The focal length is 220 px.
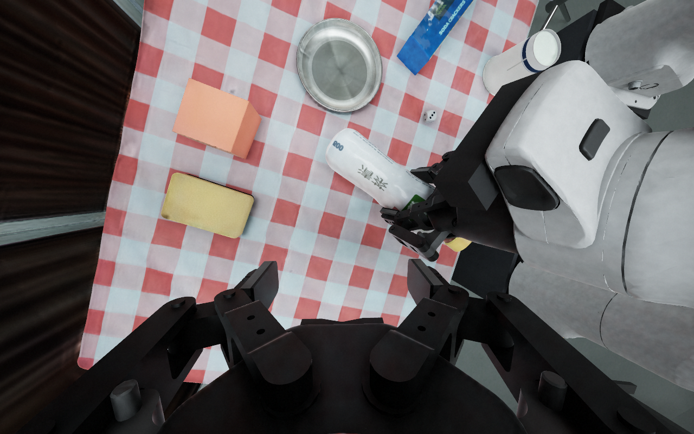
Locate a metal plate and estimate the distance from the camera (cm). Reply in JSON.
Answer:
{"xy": [350, 82], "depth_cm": 36.7}

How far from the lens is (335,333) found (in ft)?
0.245

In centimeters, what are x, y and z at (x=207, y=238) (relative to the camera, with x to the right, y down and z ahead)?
(-22.5, 3.5, 35.3)

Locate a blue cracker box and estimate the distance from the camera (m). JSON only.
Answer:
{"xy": [437, 31], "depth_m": 0.337}

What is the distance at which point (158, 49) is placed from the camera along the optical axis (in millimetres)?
312

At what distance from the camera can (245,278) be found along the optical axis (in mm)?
124

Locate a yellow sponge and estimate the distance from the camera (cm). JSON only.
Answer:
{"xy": [198, 209], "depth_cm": 31.8}

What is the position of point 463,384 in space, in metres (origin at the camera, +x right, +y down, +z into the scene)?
(0.030, 0.043, 0.056)

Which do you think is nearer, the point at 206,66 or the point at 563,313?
the point at 206,66

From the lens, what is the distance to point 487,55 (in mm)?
407

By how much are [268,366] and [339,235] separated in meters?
0.341

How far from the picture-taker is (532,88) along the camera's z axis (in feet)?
0.371

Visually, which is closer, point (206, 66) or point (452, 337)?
point (452, 337)

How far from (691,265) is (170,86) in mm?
503

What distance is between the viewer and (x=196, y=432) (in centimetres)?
4.7

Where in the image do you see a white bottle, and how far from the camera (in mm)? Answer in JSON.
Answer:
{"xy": [375, 179], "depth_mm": 277}

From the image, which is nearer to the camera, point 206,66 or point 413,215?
point 413,215

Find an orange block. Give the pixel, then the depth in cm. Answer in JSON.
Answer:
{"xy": [209, 113], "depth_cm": 27.5}

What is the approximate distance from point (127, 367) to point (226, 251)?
1.079ft

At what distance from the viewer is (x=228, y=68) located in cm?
33.2

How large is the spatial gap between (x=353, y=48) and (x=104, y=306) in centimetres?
56.3

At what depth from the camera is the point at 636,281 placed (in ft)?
0.333
